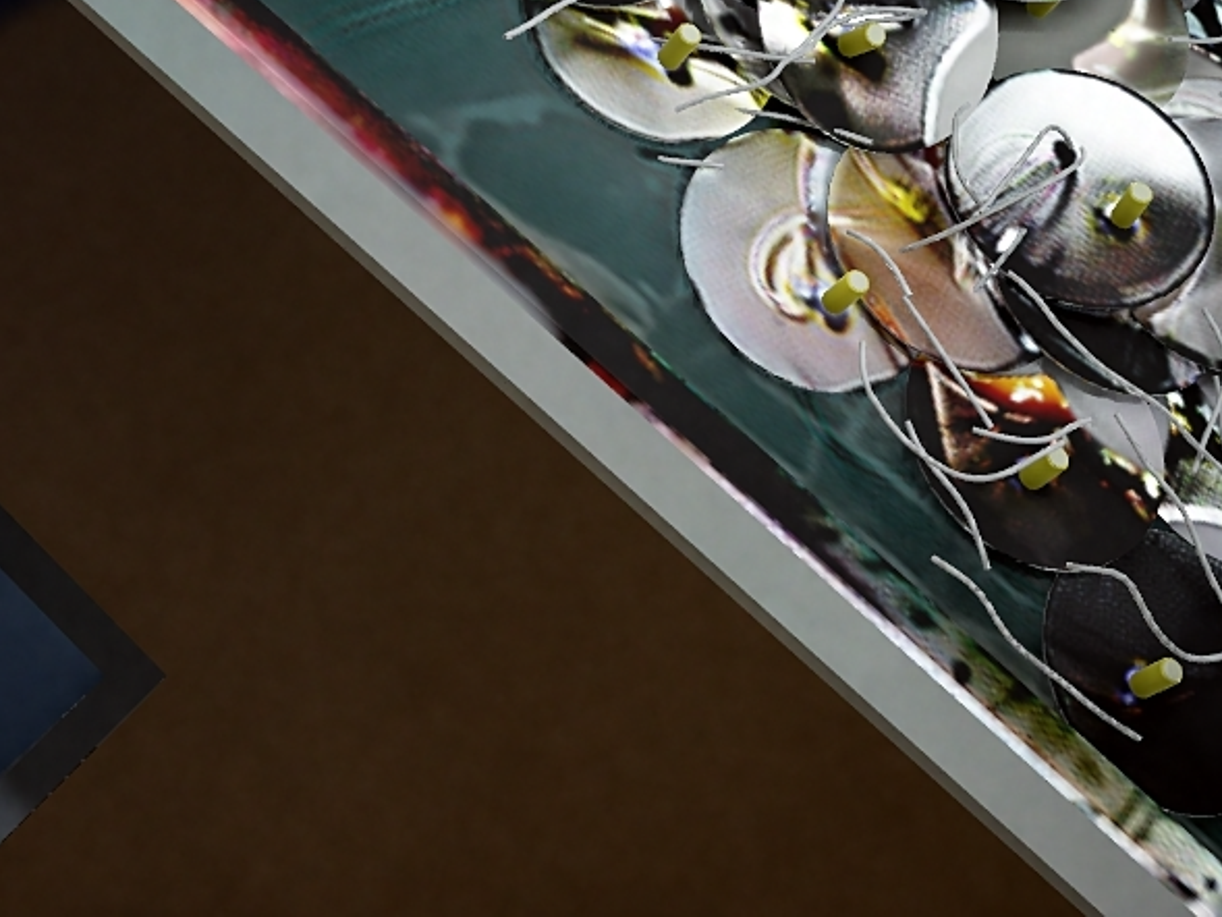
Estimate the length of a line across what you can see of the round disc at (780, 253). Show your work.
Physical span ≈ 7.6 cm
Edges: (738, 137), (832, 393)
Apparent span = sqrt((832 - 738)^2 + (393 - 137)^2) = 273 px
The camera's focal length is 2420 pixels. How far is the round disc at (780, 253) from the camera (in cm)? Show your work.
Depth = focal length * physical span / apparent span = 2420 * 7.6 / 273 = 67.4 cm
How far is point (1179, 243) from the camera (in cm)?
67.6
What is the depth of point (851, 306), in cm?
65.2
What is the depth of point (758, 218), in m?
0.653
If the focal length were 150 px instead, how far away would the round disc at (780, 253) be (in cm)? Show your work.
Depth = focal length * physical span / apparent span = 150 * 7.6 / 273 = 4.2 cm
